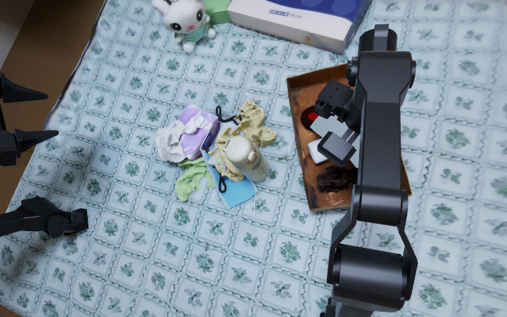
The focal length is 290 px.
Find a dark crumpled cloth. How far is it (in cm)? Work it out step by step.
Location: (337, 177)
Endpoints: (337, 168), (337, 192)
Apparent size = 192 − 168 = 24 px
Physical size ≈ 5.7 cm
Depth = focal length × physical size ÷ apparent size = 290 × 5.7 ÷ 24 = 68.9 cm
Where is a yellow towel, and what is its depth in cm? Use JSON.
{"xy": [248, 115], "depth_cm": 75.1}
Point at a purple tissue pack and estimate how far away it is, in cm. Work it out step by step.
Location: (192, 141)
Endpoints: (183, 151), (206, 111)
Apparent size = √((206 − 183)² + (151 − 111)²) = 46 px
Physical size ≈ 12.3 cm
Depth = focal length × physical size ÷ apparent size = 290 × 12.3 ÷ 46 = 77.5 cm
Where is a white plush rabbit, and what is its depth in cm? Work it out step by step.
Location: (183, 18)
Endpoints: (167, 29), (204, 6)
Apparent size = √((204 − 167)² + (29 − 6)²) = 44 px
Physical size ≈ 12.3 cm
Depth = focal length × physical size ÷ apparent size = 290 × 12.3 ÷ 44 = 81.1 cm
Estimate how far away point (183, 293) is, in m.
0.715
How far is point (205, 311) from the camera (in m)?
0.691
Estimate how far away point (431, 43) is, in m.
0.714
